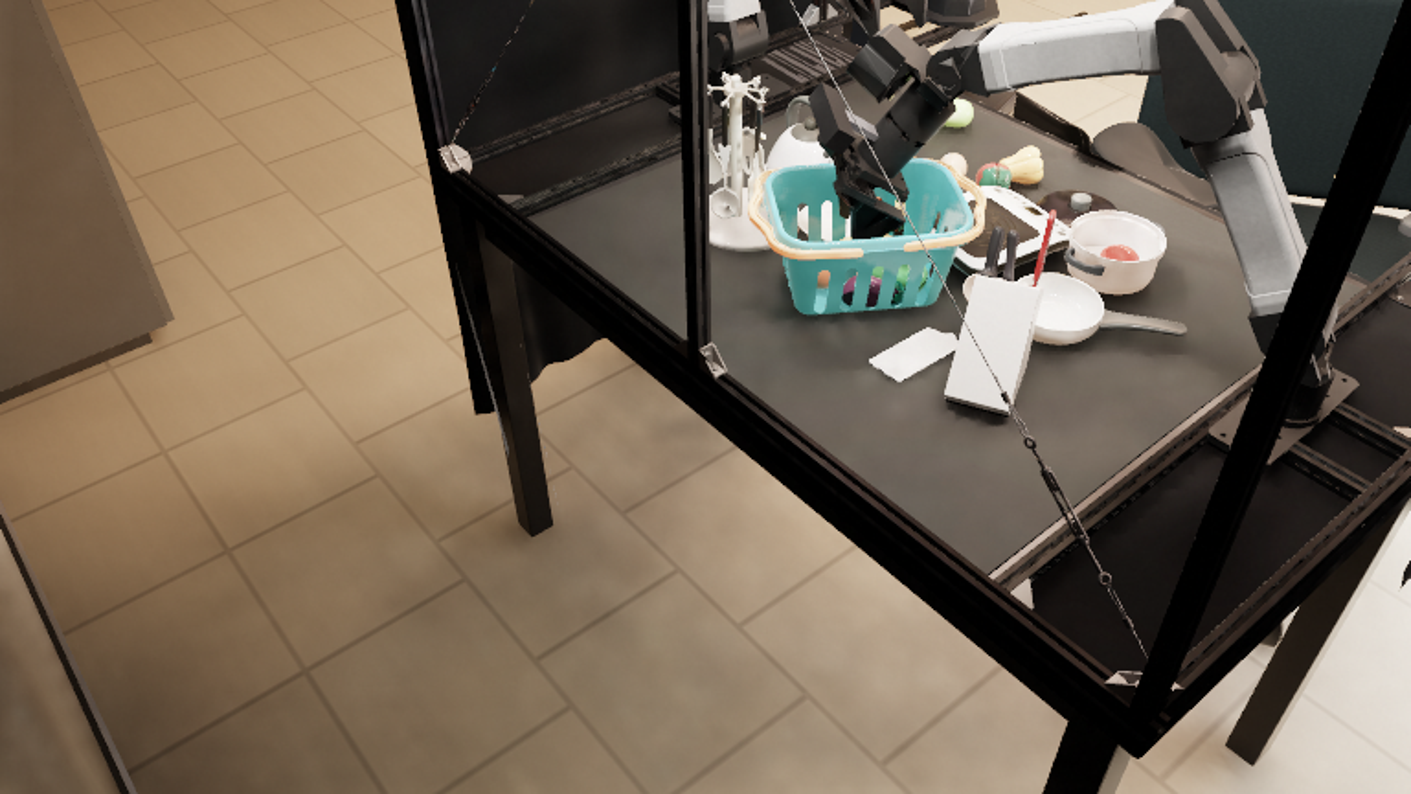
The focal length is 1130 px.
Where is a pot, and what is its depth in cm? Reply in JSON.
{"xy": [1138, 230], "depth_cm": 143.6}
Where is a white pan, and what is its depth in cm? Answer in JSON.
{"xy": [1075, 298], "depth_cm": 138.4}
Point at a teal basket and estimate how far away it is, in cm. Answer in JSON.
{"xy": [803, 263], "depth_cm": 130.7}
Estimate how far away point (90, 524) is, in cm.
217.3
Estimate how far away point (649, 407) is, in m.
2.398
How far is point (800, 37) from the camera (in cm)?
196.9
